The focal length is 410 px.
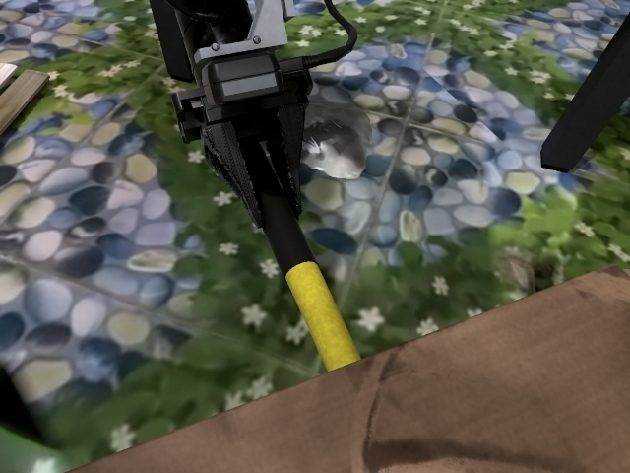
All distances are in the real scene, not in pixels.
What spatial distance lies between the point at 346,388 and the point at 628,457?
0.328 ft

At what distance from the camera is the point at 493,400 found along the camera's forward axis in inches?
5.91

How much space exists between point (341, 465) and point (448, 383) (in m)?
0.050

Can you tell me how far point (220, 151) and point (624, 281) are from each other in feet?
0.790

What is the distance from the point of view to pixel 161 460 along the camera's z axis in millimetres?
133

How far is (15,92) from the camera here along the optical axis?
621mm

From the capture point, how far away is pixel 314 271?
27.9 centimetres

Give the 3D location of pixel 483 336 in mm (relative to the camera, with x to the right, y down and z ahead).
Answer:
(68, 41, 165)

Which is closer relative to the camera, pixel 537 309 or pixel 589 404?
pixel 589 404

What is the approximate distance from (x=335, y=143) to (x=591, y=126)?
13.62 inches

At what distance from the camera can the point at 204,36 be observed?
0.294 metres

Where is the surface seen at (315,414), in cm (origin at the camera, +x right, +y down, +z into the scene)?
(0.0, 6.3, 14.4)

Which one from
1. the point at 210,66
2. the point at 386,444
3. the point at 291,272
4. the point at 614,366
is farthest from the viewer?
the point at 291,272

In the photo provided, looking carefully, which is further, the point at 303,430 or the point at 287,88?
the point at 287,88

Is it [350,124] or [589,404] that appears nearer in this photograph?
[589,404]

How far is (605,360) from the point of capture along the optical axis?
16.2cm

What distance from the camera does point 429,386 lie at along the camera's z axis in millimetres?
152

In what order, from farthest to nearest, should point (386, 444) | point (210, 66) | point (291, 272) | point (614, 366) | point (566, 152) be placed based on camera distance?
point (566, 152)
point (291, 272)
point (210, 66)
point (614, 366)
point (386, 444)

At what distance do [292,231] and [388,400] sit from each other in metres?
0.168

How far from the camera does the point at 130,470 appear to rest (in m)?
0.131

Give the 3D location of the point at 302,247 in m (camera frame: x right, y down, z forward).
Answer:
(-0.009, 0.008, 0.288)

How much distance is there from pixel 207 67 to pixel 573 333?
0.219m

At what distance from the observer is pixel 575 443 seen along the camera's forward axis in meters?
0.143
